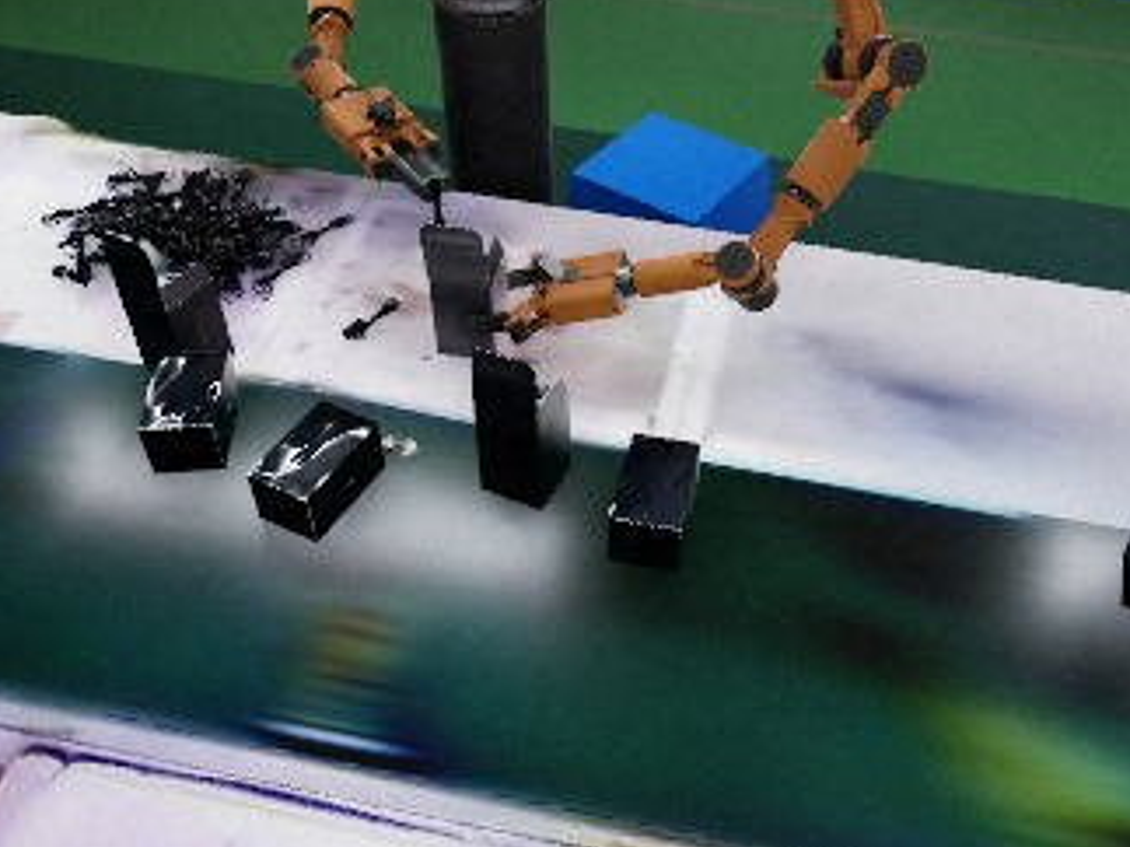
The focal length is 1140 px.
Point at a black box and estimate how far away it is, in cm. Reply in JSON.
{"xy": [540, 453], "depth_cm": 113.8}
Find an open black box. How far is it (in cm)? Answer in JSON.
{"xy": [194, 309], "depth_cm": 125.5}
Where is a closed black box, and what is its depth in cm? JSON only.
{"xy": [306, 498], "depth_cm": 110.2}
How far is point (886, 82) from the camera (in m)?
1.300
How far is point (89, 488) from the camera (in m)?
1.184
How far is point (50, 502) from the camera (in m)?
1.168
